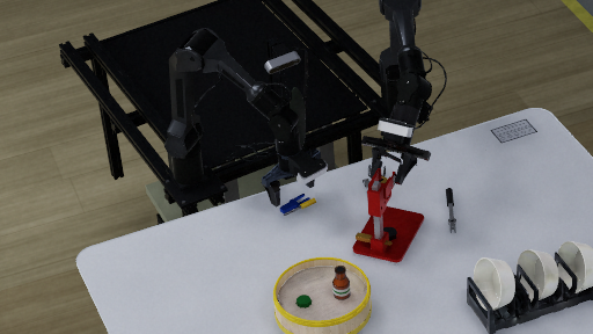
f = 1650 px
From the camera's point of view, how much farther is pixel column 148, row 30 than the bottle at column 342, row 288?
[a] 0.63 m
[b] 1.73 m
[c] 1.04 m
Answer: c
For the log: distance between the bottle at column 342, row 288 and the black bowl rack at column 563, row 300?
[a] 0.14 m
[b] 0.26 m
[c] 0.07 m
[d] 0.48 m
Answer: d
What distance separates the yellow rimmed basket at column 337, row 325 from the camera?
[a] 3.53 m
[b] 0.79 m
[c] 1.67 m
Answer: a
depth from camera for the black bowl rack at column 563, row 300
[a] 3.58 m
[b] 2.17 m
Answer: a
